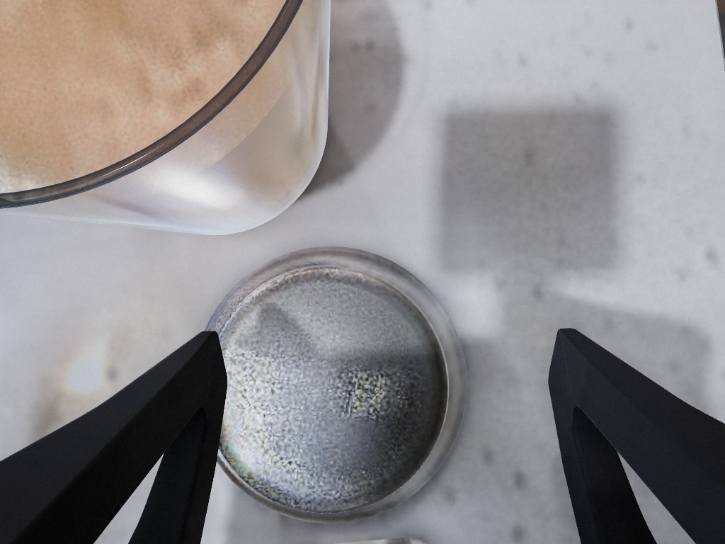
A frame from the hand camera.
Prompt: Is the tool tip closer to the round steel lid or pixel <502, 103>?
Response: the round steel lid

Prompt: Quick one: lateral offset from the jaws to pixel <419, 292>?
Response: 0.9 cm right

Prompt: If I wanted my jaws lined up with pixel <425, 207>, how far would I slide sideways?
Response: 1.1 cm right

